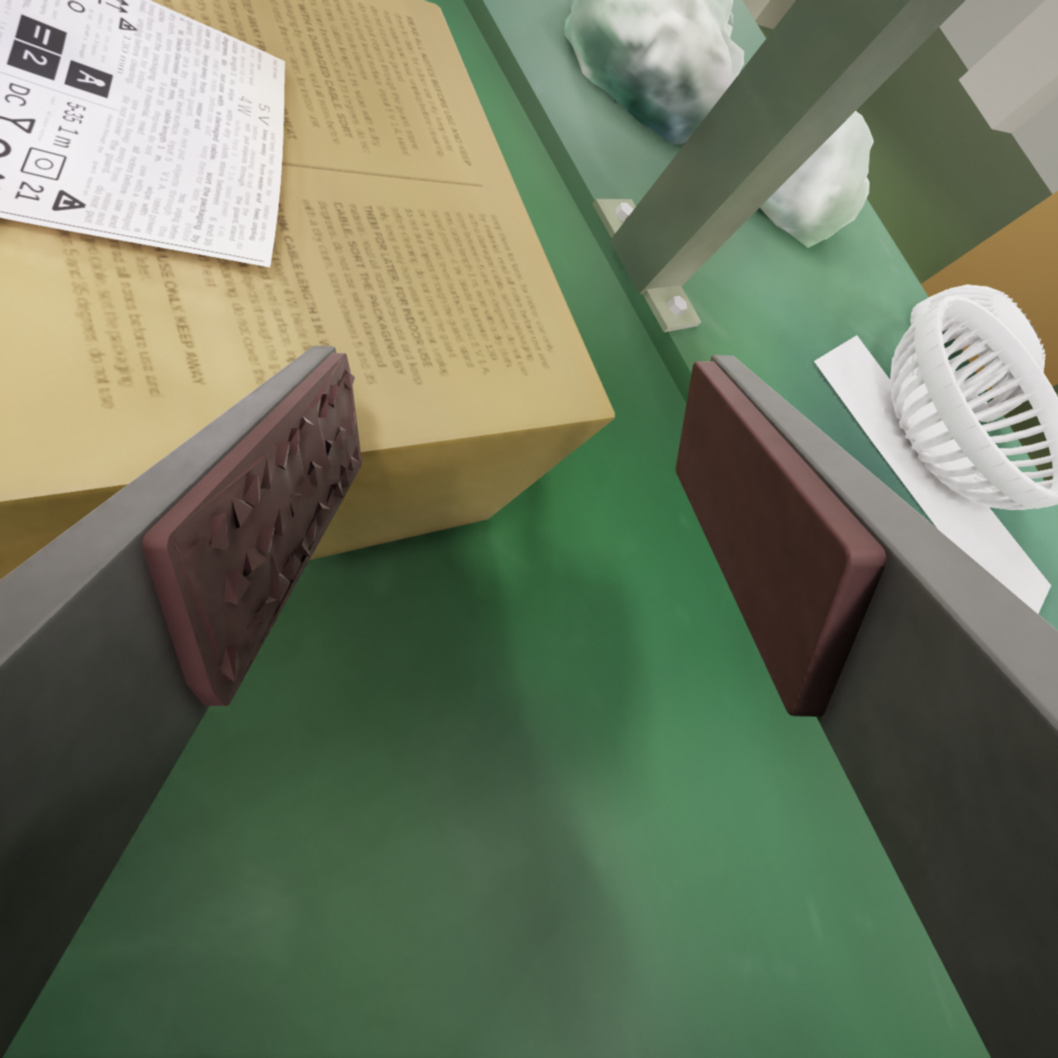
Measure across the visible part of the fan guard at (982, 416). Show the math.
True size ≈ 15.5 cm
Edge pixels: (913, 323), (1048, 506)
Apparent size = √((1048 − 913)² + (506 − 323)²) = 227 px
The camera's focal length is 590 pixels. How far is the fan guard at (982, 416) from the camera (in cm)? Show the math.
Depth = focal length × true size ÷ apparent size = 590 × 15.5 ÷ 227 = 40.3 cm
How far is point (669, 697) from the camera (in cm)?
26.8
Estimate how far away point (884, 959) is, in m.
0.272
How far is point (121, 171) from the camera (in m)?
0.134
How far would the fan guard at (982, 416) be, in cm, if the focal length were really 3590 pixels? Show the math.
Depth = focal length × true size ÷ apparent size = 3590 × 15.5 ÷ 227 = 245.1 cm
